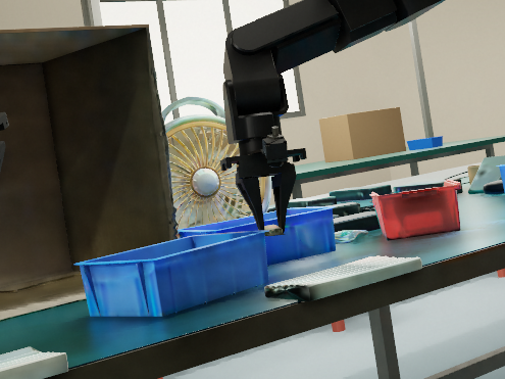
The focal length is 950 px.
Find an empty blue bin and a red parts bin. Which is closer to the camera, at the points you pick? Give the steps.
Empty blue bin: at (129, 291), depth ≈ 102.9 cm
Red parts bin: at (420, 222), depth ≈ 137.8 cm
Comparison: 102.9 < 137.8
Closer to the camera: empty blue bin
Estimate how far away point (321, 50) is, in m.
1.288
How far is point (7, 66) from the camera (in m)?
1.511
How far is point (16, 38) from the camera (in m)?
1.256
